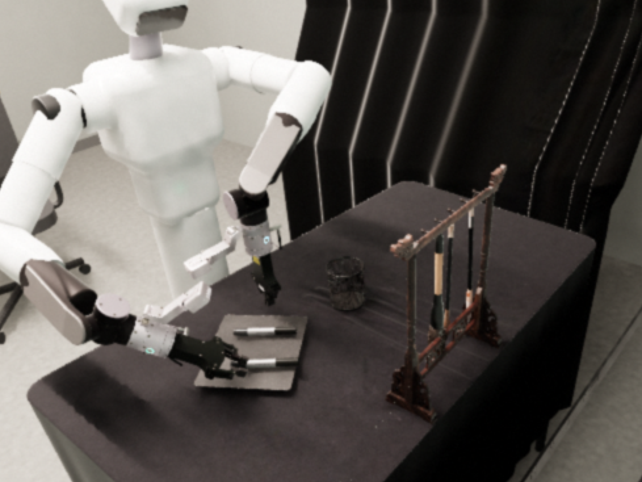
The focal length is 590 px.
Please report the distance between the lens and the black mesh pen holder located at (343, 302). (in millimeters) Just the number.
1326
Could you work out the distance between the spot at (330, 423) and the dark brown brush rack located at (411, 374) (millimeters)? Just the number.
178
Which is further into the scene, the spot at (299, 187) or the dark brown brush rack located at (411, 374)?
spot at (299, 187)
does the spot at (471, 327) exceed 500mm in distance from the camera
Yes.
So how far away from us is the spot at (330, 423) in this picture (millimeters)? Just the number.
1048
